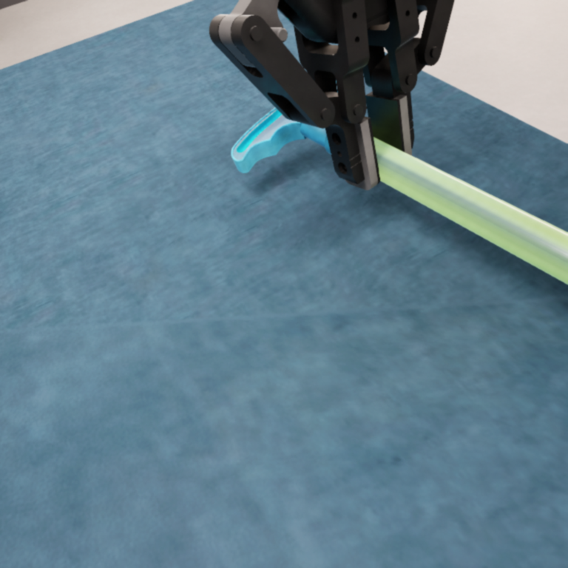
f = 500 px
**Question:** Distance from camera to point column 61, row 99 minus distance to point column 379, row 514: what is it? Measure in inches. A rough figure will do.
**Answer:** 10

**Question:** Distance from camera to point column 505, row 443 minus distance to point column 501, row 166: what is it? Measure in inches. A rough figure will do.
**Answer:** -4

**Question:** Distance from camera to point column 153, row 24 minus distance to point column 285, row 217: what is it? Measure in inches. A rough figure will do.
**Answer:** 8

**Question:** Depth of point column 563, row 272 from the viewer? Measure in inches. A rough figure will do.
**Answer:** 8

